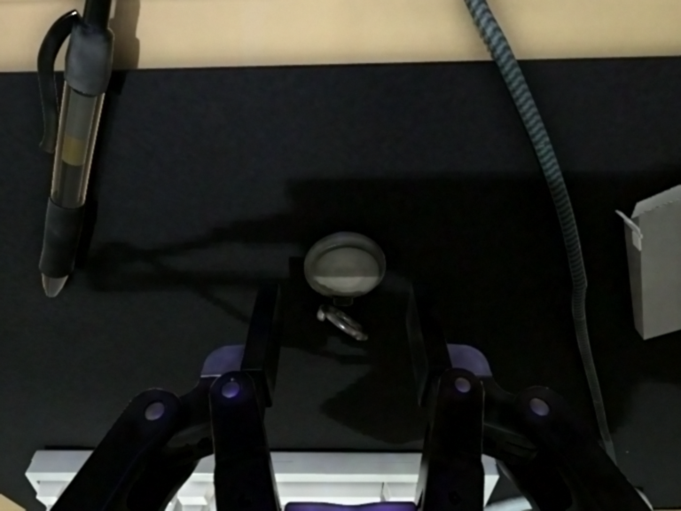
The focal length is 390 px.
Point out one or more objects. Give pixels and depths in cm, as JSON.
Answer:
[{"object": "black pen", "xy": [87, 76], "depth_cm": 10.8}, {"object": "braided cable", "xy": [479, 10], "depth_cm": 10.7}, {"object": "round disc", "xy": [354, 266], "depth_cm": 15.5}]

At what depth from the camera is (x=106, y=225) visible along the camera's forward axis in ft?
0.501

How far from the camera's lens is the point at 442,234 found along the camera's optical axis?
0.158 m

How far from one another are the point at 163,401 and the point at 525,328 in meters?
0.169

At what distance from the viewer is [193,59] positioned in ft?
0.389

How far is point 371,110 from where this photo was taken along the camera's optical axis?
0.411 feet

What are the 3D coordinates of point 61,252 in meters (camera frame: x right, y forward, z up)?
(-0.105, 0.148, 0.001)

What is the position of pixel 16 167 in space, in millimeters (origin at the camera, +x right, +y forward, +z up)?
(-112, 136, 31)

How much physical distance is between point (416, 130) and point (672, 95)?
80 millimetres

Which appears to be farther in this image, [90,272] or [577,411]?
[577,411]

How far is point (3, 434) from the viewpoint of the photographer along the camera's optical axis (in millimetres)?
261

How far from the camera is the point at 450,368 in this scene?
0.110 m

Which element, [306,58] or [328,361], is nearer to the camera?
[306,58]

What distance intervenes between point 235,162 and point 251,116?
18 millimetres

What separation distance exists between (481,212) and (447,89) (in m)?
0.051

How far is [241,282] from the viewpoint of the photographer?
0.570 feet

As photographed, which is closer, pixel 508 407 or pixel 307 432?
pixel 508 407

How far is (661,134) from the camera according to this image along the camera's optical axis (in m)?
0.132
